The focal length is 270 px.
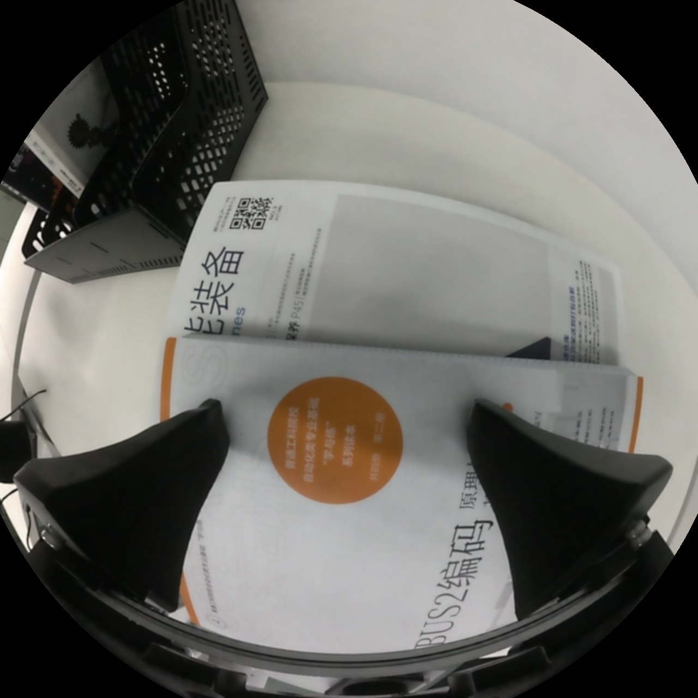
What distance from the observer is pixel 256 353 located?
0.098 m

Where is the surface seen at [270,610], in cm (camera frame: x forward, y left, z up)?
(8.3, 3.9, -13.1)

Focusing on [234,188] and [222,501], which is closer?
[222,501]

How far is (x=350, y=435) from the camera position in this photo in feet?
0.304

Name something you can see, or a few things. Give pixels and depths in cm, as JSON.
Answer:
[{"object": "black book stand", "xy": [162, 233], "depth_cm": 14.0}]

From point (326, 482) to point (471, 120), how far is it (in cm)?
36.5

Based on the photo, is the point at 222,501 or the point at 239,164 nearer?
the point at 222,501

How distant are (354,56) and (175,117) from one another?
0.231 metres

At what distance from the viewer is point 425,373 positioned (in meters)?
0.094

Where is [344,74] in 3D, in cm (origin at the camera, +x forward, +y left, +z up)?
(20.6, 0.5, 34.3)

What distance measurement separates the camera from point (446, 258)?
120 millimetres

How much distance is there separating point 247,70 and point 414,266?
0.300 meters

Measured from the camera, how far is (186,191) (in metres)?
0.208

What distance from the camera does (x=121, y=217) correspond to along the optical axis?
11.0 centimetres

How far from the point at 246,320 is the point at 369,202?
0.087m

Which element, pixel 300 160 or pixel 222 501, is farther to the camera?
pixel 300 160

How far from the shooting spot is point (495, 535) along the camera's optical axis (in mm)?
85

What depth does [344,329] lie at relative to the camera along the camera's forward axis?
0.386ft
